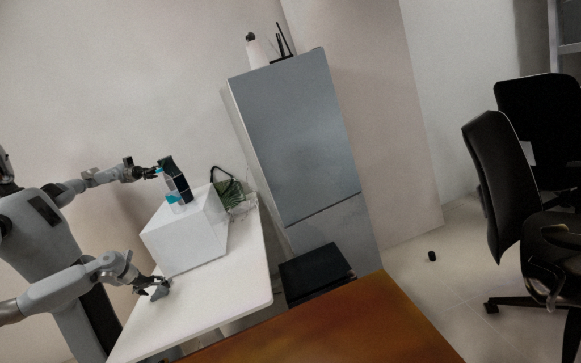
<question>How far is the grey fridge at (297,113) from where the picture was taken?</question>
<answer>Approximately 1.39 metres</answer>
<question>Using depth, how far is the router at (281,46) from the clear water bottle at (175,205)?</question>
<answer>Approximately 1.12 metres</answer>
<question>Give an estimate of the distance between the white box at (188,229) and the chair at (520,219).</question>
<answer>Approximately 1.59 metres</answer>
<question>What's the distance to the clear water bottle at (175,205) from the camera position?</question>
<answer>Approximately 1.30 metres</answer>
